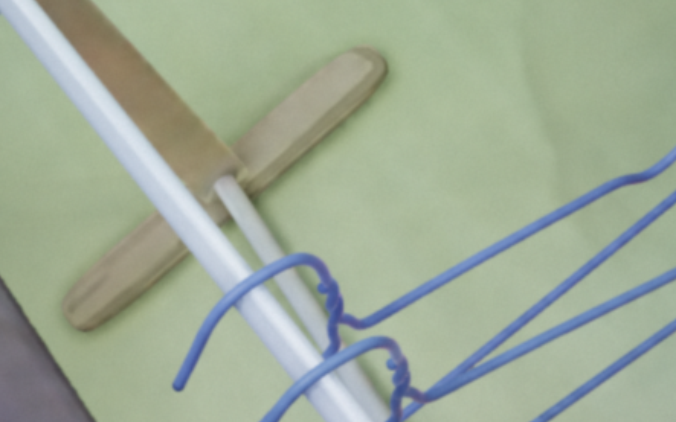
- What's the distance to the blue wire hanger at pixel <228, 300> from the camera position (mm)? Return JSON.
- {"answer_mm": 637}
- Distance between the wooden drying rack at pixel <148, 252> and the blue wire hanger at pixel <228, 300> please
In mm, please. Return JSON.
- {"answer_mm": 524}
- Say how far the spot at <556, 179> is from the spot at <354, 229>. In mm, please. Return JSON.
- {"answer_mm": 117}
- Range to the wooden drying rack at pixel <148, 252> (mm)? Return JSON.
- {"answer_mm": 1156}
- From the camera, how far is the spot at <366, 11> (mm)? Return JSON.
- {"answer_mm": 1166}
